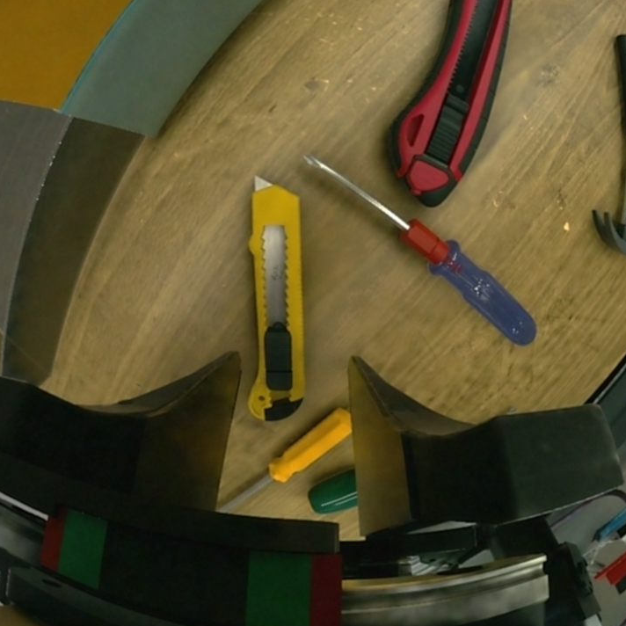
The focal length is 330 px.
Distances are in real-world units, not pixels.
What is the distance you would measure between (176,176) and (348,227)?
0.296ft

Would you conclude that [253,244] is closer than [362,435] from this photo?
No

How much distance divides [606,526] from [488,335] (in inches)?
21.88

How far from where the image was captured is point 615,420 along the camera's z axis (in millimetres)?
216

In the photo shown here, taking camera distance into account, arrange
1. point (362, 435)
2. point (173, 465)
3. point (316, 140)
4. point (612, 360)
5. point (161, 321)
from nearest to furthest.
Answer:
point (173, 465) → point (362, 435) → point (316, 140) → point (161, 321) → point (612, 360)

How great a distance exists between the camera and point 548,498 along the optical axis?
0.083 ft

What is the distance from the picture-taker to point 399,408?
0.273 ft

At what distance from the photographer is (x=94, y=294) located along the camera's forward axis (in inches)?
6.49

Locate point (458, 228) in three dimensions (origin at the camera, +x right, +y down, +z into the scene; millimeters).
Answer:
(76, -45, 157)

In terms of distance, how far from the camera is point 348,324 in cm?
17.5

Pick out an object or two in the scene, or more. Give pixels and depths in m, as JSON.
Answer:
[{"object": "green screwdriver", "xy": [331, 493], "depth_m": 0.194}, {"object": "yellow utility knife", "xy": [285, 383], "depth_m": 0.170}, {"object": "yellow screwdriver", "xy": [315, 437], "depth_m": 0.187}]

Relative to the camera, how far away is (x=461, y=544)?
0.195 feet

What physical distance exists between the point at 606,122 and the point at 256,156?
227 mm

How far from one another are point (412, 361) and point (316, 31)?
7.38 inches

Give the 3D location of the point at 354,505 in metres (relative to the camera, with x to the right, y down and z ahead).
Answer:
(0.029, 0.130, 0.194)

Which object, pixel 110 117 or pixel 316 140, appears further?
pixel 316 140

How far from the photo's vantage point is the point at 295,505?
23.0cm

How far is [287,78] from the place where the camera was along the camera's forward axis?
0.130m
